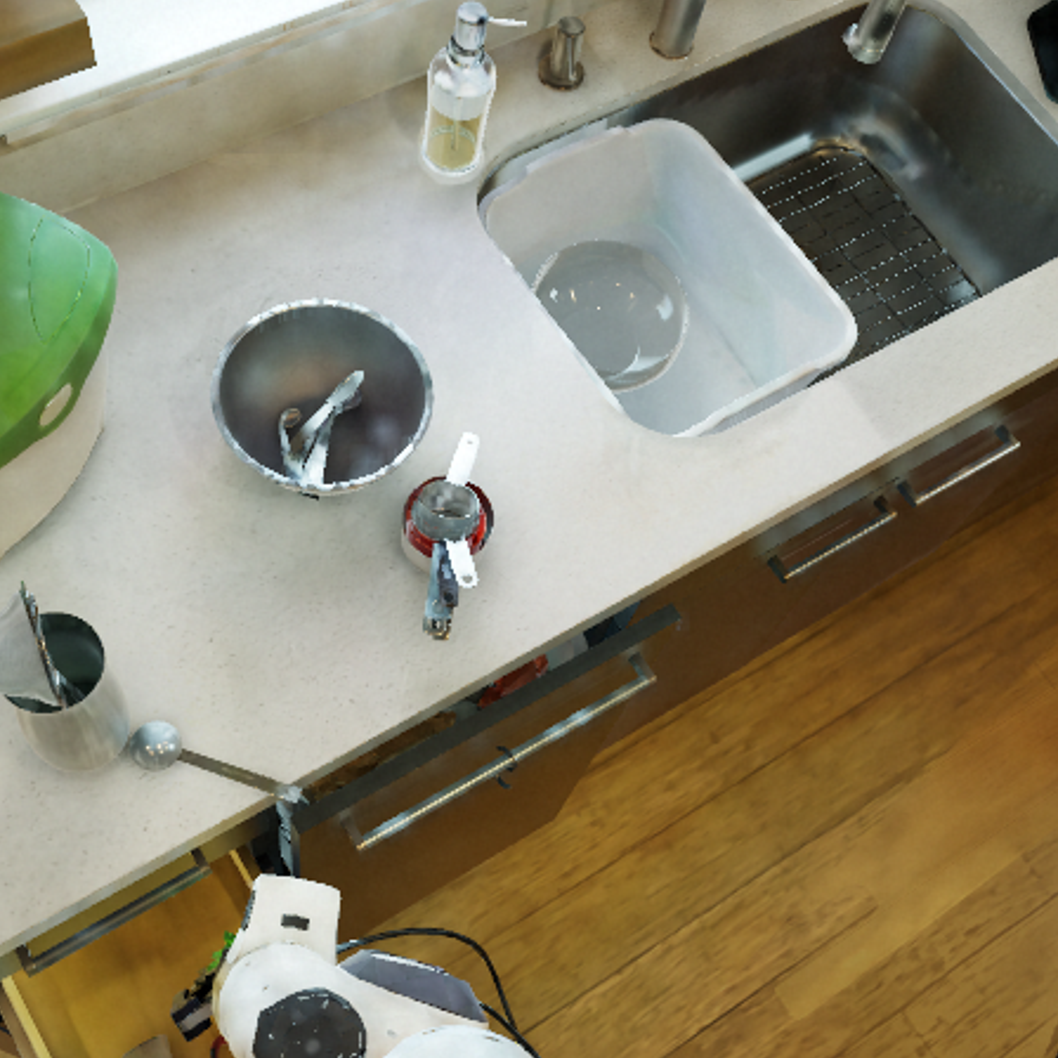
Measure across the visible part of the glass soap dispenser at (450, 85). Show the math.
Actual span ≈ 6.5 cm
Opposite edges: (427, 77), (490, 99)
Span in pixels = √((490 - 427)² + (99 - 77)²) = 67 px
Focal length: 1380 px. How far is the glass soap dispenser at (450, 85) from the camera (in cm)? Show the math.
Depth = focal length · actual span / span in pixels = 1380 · 6.5 / 67 = 133.9 cm
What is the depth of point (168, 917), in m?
1.405
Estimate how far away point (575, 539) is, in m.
1.294
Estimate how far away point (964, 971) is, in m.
2.104
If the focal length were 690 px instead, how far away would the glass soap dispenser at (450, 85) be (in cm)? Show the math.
Depth = focal length · actual span / span in pixels = 690 · 6.5 / 67 = 66.9 cm
